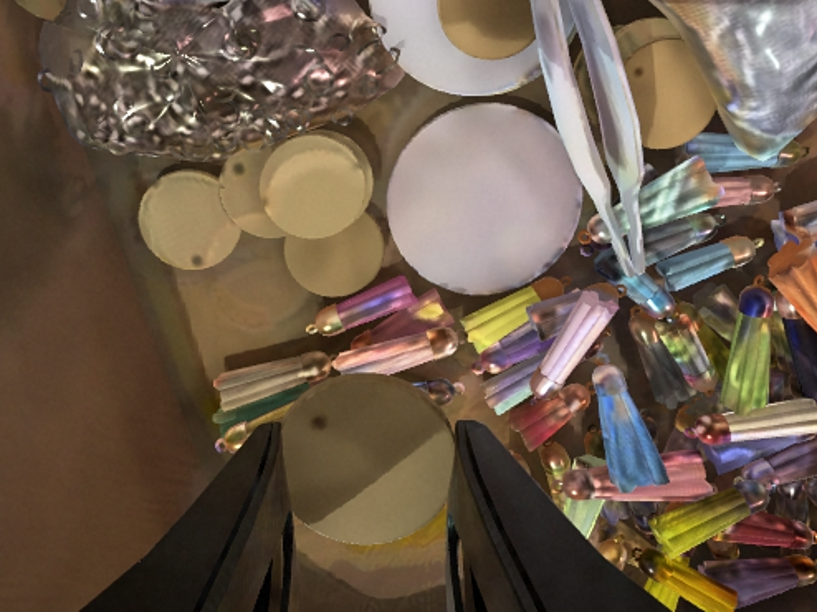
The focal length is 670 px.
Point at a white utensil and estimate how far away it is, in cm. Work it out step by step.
Position in the image: (622, 131)
Opposite edges: (539, 55), (613, 34)
Apparent span = √((613 − 539)² + (55 − 34)²) = 77 px
Actual span ≈ 1.7 cm
Distance = focal length × actual span / apparent span = 670 × 1.7 / 77 = 14.8 cm
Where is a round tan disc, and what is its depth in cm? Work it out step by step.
Position in the image: (324, 270)
Opposite edges: (291, 273), (385, 243)
Apparent span = √((385 − 291)² + (273 − 243)²) = 99 px
Actual span ≈ 2.6 cm
Distance = focal length × actual span / apparent span = 670 × 2.6 / 99 = 17.6 cm
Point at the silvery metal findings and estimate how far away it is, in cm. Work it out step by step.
Position in the image: (316, 63)
Opposite edges: (203, 116), (362, 11)
Apparent span = √((362 − 203)² + (116 − 11)²) = 191 px
Actual span ≈ 4.5 cm
Distance = focal length × actual span / apparent span = 670 × 4.5 / 191 = 15.8 cm
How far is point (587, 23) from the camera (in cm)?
15.0
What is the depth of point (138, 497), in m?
0.171
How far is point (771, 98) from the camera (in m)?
0.152
